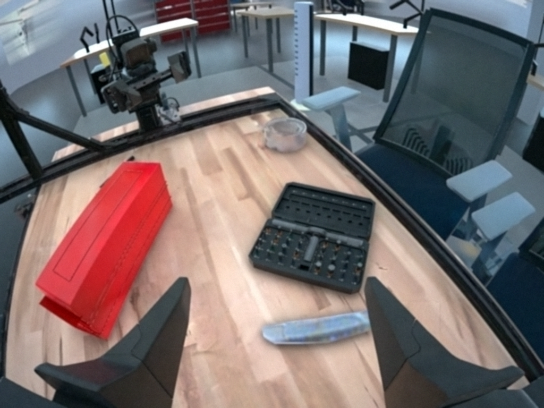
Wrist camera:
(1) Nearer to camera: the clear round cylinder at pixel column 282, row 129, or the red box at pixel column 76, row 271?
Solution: red box
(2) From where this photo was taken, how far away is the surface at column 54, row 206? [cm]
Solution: 51.6
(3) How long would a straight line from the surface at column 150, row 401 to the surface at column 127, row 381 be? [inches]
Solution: 0.8
